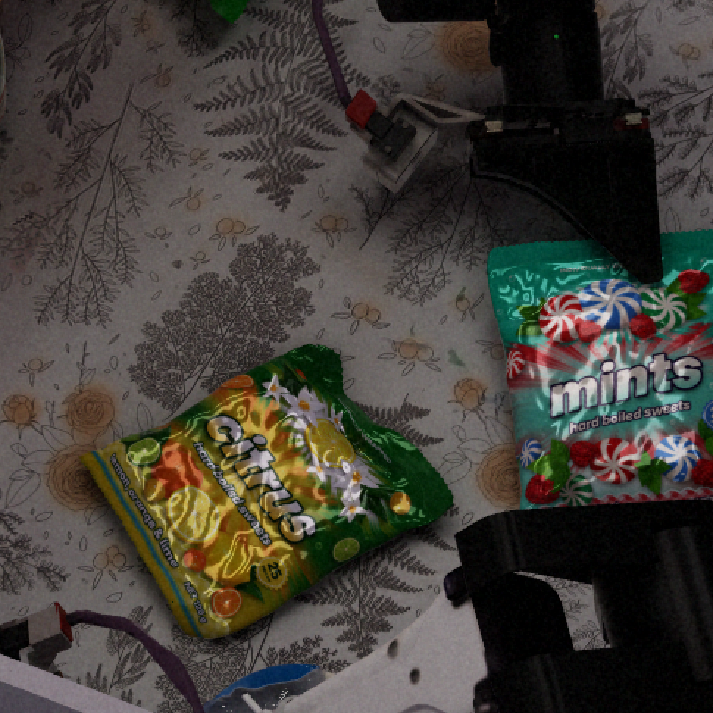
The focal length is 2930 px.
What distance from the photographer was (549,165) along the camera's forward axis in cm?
162.9

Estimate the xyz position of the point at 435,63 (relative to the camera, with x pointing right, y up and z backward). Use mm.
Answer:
(48, 177, -1764)

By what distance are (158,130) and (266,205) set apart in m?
0.08

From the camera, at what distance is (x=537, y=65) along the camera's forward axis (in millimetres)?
1635

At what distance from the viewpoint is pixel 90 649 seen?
1581 millimetres

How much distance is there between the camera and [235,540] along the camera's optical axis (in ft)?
5.21

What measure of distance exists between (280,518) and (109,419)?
0.403 ft

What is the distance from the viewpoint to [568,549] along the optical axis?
1.14 m

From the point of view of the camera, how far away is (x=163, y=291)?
1.69 meters

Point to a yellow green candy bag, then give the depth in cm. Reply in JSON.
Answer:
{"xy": [277, 494], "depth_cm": 160.0}

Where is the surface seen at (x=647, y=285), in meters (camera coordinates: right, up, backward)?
(0.165, 0.040, -1.652)

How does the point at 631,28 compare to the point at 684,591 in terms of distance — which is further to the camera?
the point at 631,28

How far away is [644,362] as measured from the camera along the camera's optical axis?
5.340 feet

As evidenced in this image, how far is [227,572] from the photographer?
5.185 feet

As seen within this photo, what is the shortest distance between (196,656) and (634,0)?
0.50 m

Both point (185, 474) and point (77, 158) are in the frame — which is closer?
point (185, 474)

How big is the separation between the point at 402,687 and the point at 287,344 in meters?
0.53

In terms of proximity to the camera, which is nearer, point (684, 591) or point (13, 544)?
point (684, 591)
